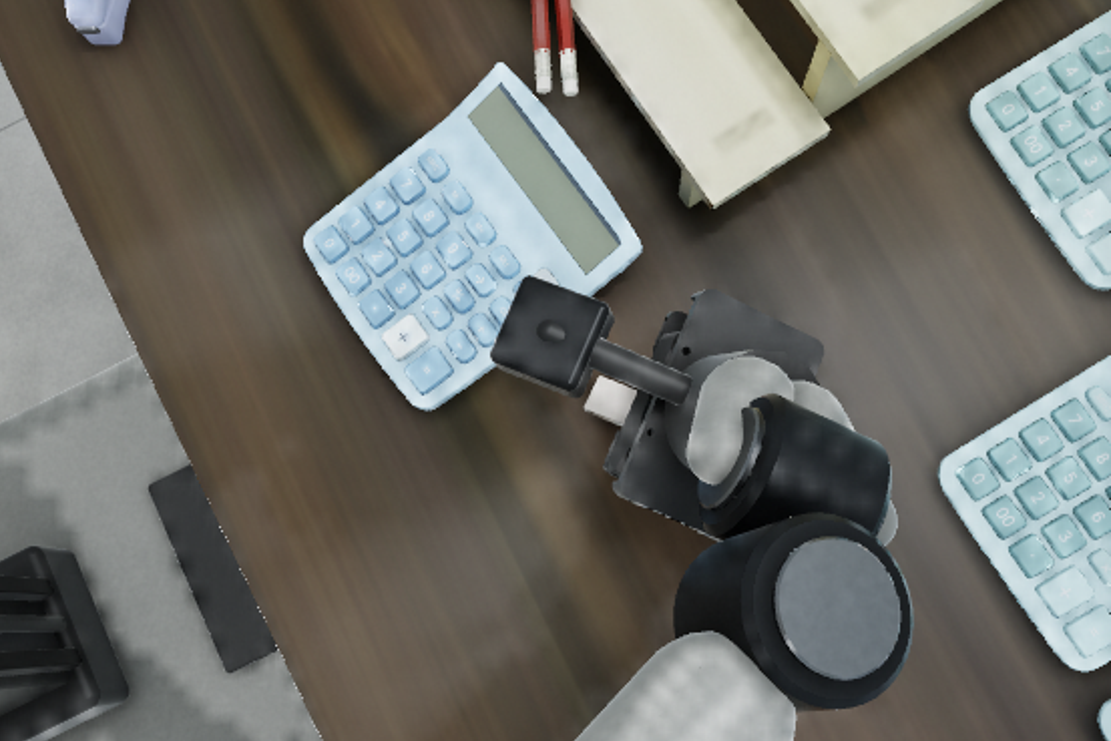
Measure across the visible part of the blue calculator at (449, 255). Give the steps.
Real size ~ 15.3 cm
Opposite edges: (355, 331), (580, 151)
Size in pixels = sqrt((580 - 355)**2 + (331 - 151)**2) = 288 px
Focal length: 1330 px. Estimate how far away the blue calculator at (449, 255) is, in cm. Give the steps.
Depth = focal length * real size / size in pixels = 1330 * 15.3 / 288 = 70.7 cm
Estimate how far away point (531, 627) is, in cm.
69.1
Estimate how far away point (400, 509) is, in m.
0.71
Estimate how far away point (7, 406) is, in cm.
153.9
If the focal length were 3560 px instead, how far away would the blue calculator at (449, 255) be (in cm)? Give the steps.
Depth = focal length * real size / size in pixels = 3560 * 15.3 / 288 = 189.1 cm
